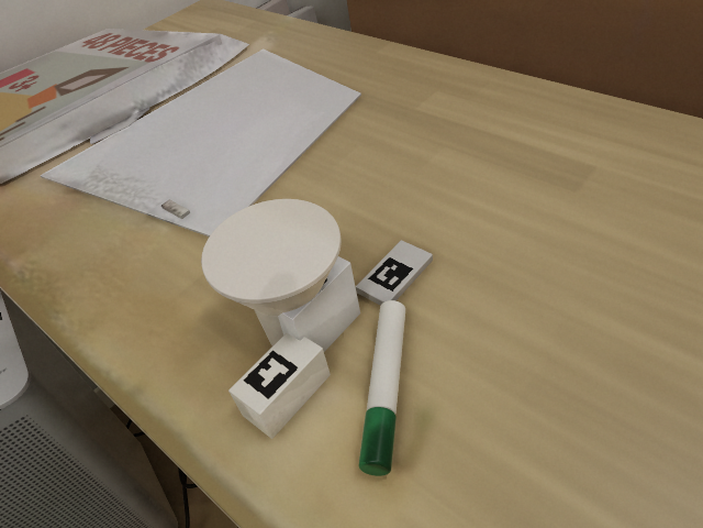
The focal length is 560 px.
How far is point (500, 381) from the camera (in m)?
0.378
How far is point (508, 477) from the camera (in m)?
0.333
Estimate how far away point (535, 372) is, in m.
0.379
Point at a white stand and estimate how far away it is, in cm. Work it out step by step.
Position in the image: (303, 314)
Opposite edges: (217, 227), (338, 336)
Span in pixels = √((338 - 217)² + (336 - 227)²) = 163 px
Actual span ≈ 11.8 cm
Distance = focal length × actual span / span in pixels = 560 × 11.8 / 163 = 40.5 cm
